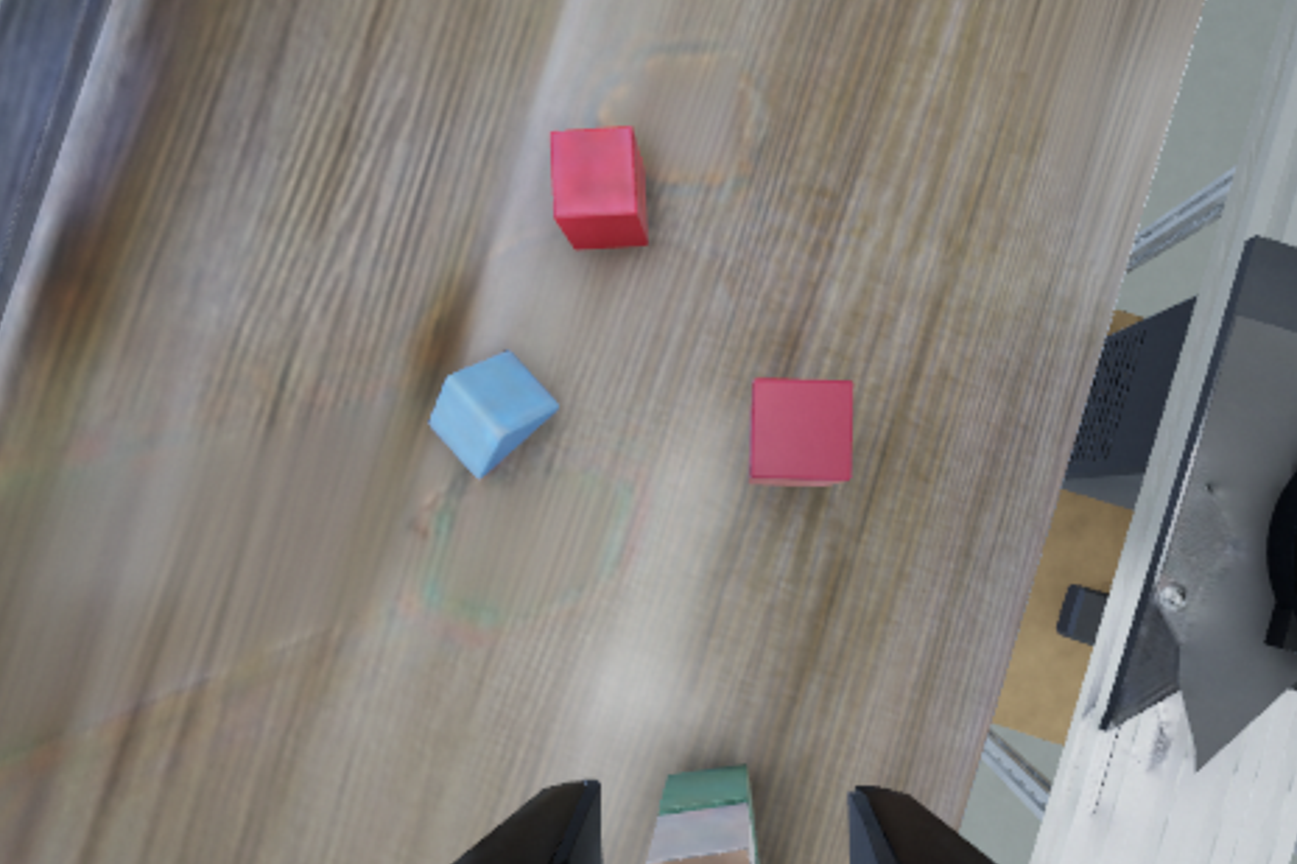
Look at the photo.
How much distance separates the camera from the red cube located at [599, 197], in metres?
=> Looks like 0.233 metres.
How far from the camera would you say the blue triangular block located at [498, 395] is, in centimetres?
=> Its depth is about 24.9 centimetres.
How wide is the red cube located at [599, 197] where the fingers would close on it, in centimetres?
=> Something like 3.1 centimetres.
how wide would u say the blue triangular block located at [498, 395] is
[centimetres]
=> 4.1 centimetres
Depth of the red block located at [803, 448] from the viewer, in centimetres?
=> Roughly 19.9 centimetres from the viewpoint.
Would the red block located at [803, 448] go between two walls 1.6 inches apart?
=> yes
